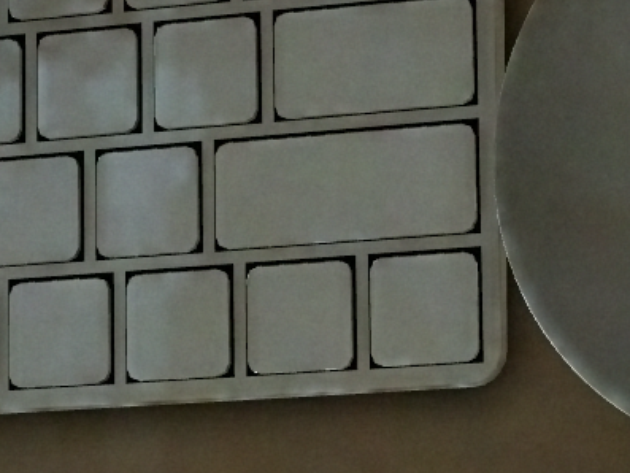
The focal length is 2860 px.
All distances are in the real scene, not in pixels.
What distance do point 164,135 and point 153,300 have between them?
0.97 inches

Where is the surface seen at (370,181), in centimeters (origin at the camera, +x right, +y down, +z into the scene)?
(0.8, -0.8, 41.2)

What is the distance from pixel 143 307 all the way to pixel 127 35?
4.1 centimetres

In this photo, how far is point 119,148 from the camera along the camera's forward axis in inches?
16.77

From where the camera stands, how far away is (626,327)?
311mm

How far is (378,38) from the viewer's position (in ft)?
1.36

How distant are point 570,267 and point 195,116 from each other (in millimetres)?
119

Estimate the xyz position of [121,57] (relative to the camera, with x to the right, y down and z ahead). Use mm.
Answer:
(-29, -27, 427)

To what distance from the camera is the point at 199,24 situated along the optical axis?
42.3cm

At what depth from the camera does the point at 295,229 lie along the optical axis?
41.5cm

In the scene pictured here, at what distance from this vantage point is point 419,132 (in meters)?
0.41

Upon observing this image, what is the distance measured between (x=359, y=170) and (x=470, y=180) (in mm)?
17

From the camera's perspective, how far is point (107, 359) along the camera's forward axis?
0.42 metres

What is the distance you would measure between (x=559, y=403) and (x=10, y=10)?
103 millimetres

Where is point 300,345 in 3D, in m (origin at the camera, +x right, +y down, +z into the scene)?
(-0.002, 0.016, 0.413)

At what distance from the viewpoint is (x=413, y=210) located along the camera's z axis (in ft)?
1.34

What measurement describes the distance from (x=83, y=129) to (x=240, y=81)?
0.03 m

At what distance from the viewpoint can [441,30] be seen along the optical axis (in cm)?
41.2
